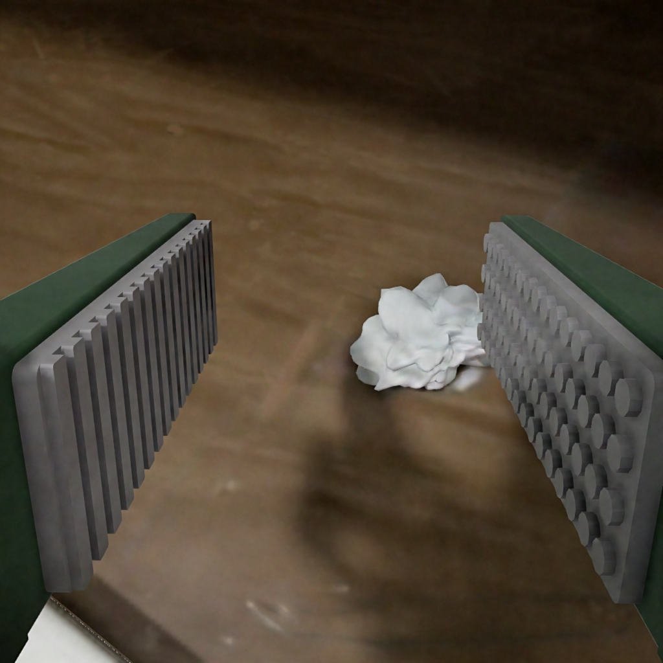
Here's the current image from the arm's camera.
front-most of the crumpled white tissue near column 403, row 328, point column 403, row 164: crumpled white tissue near column 403, row 328
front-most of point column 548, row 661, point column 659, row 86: point column 548, row 661
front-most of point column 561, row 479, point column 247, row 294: point column 561, row 479
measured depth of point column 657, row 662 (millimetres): 208
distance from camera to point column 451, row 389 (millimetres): 237
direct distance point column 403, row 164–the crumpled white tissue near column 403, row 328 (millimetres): 77
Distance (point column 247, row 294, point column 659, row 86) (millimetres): 186
